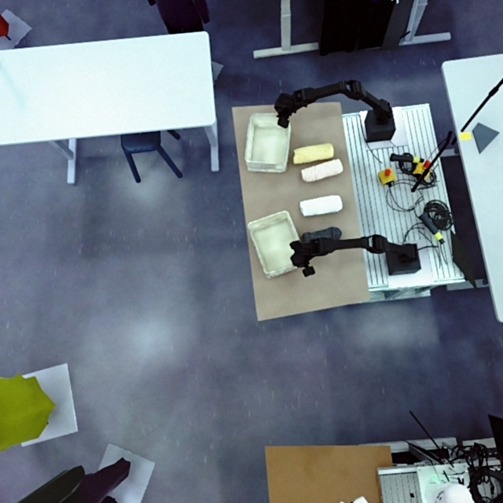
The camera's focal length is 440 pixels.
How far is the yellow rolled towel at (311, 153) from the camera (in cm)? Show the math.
True size ≈ 21.0 cm
Edges: (294, 156), (333, 150)
Size in the image = √((333 - 294)² + (156 - 150)²) = 39 px
Distance from the camera = focal length × true size / size in the image = 440 × 21.0 / 39 = 236.9 cm
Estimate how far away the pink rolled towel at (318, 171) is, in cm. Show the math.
True size ≈ 21.9 cm
Edges: (302, 176), (341, 165)
Size in the image = √((341 - 302)² + (176 - 165)²) = 41 px
Distance from the camera = focal length × true size / size in the image = 440 × 21.9 / 41 = 235.0 cm
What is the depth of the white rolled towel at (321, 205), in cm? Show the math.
True size ≈ 21.7 cm
Edges: (301, 209), (341, 202)
Size in the image = √((341 - 301)² + (209 - 202)²) = 41 px
Distance from the camera = focal length × true size / size in the image = 440 × 21.7 / 41 = 232.9 cm
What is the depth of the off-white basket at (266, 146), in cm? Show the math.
True size ≈ 31.5 cm
Edges: (265, 171), (270, 113)
Size in the image = √((270 - 265)² + (171 - 113)²) = 58 px
Distance from the camera = focal length × true size / size in the image = 440 × 31.5 / 58 = 239.0 cm
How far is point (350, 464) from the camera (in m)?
2.280
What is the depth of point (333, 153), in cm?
247.4
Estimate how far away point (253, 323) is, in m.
3.188
